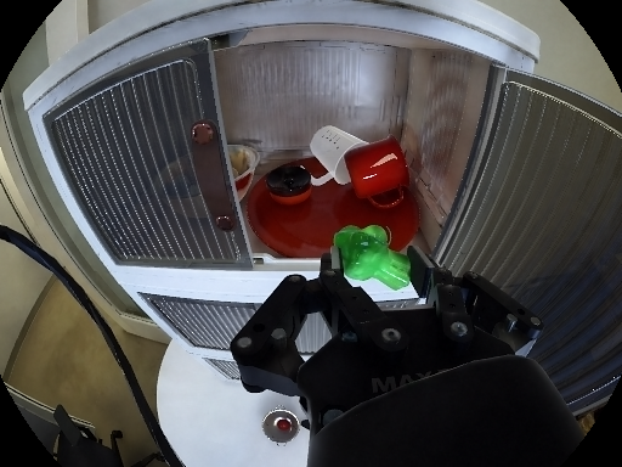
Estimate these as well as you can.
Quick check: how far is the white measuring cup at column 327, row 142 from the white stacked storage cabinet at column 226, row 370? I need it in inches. Approximately 23.4 inches.
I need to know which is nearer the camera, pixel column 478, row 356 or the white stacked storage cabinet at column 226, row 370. Pixel column 478, row 356.
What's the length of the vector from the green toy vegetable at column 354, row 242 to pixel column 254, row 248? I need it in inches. Approximately 7.5 inches.
